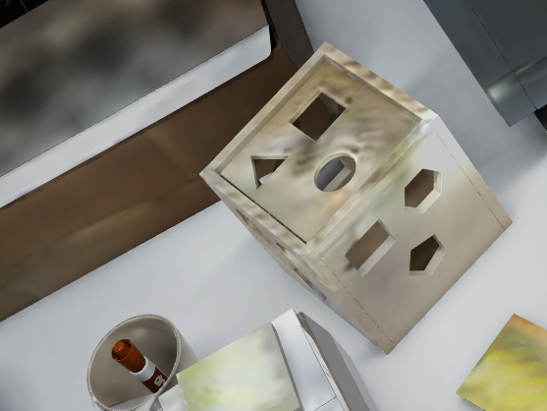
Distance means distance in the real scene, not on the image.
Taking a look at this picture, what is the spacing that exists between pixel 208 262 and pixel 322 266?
0.803ft

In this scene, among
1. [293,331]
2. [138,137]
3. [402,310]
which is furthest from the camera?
[138,137]

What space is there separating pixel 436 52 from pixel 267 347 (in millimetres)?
399

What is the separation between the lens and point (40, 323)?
169.0cm

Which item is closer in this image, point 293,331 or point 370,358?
point 293,331

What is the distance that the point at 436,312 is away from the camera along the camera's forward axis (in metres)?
1.493

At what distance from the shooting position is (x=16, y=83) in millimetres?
1667

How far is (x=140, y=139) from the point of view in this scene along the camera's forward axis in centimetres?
159.5

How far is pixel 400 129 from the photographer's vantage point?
1.424 metres

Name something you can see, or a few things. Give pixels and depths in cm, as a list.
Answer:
- yellow square block (523,360): 141.4 cm
- wooden shape sorter box (397,254): 144.7 cm

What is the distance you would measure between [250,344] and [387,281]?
145 mm

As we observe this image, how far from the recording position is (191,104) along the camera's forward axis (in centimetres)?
158.1

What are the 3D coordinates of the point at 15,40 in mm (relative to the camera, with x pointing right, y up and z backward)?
(-225, 143, -1708)

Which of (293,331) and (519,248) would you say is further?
(519,248)

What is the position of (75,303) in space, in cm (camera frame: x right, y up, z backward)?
(-17.1, -8.4, -168.4)

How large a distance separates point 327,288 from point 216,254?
0.220 metres

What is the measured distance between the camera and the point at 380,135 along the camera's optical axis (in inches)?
56.30

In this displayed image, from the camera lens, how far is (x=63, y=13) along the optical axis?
169.8cm
